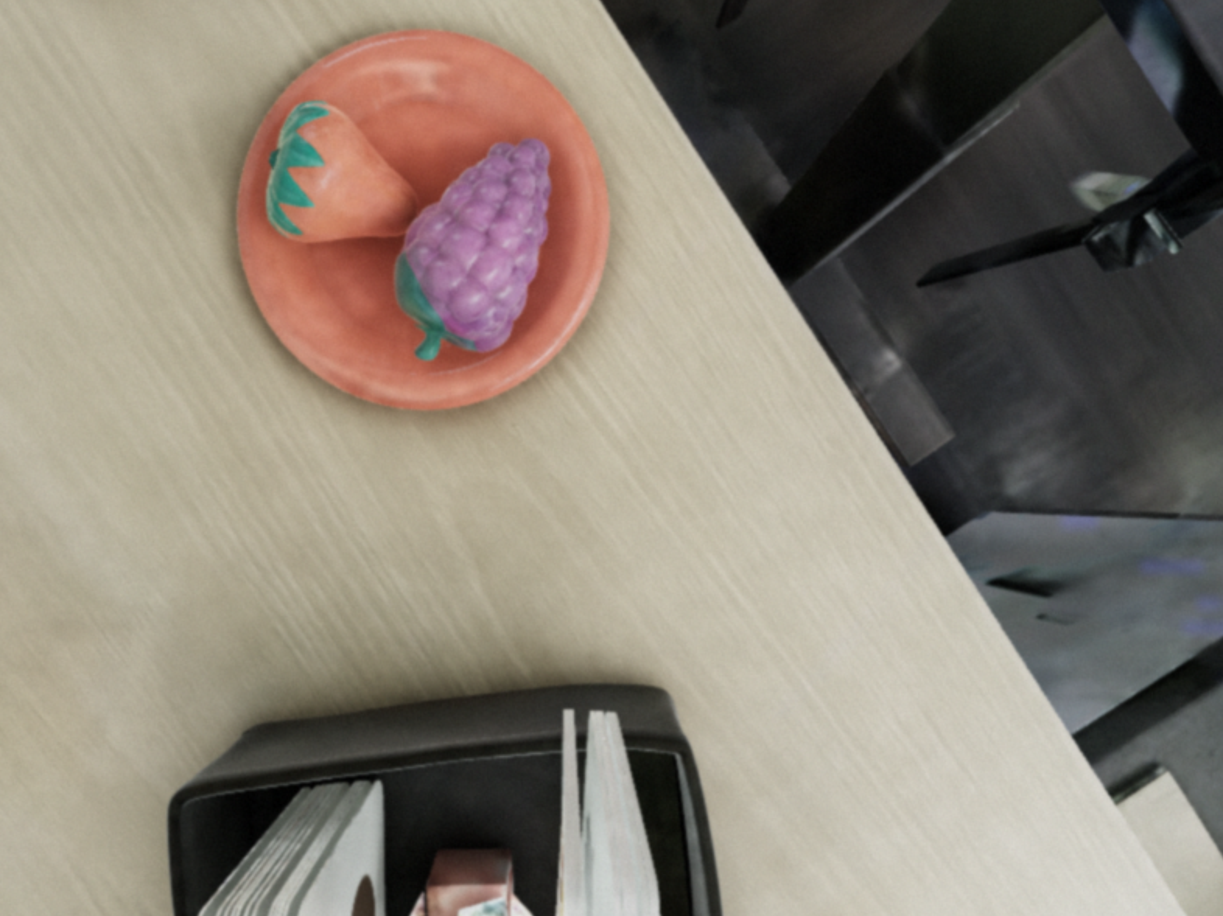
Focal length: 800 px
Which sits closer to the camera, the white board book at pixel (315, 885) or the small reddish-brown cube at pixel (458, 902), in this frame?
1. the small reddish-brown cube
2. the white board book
2
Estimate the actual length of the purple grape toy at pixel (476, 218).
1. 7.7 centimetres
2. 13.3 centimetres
1
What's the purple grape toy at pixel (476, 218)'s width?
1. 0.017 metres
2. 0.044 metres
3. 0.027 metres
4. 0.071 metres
2
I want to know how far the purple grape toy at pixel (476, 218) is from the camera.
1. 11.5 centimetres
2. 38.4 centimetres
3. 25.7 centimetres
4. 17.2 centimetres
3
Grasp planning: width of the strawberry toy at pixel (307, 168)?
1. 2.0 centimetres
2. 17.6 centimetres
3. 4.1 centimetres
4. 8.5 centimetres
3
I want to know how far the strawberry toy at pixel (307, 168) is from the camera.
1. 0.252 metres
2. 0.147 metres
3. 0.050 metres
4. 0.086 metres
1
